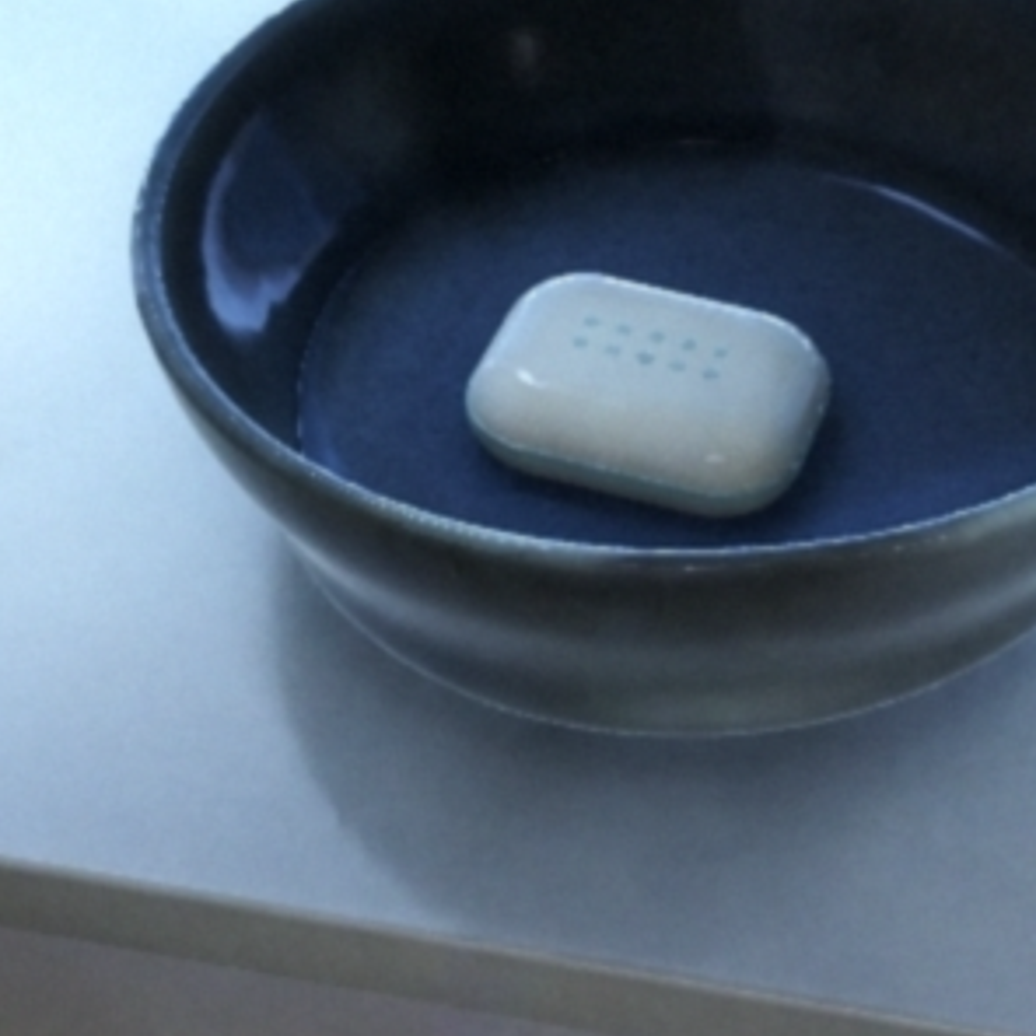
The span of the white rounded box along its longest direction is 5.9 cm.
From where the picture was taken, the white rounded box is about 45.9 cm away.
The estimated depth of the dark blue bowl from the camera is 51.3 cm.
